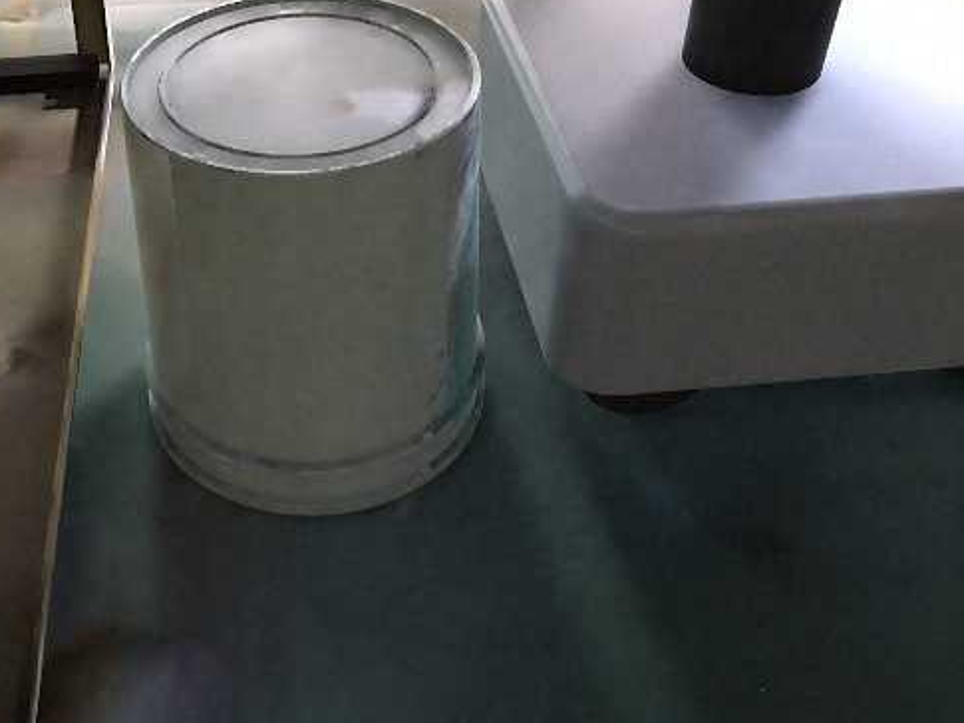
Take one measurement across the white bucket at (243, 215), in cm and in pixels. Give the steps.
True span ≈ 28.2 cm
Edges: (139, 256), (478, 251)
Span in the image = √((478 − 139)² + (256 − 251)²) = 339 px
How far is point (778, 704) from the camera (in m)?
0.853
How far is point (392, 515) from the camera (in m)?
1.001
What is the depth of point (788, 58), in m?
1.019
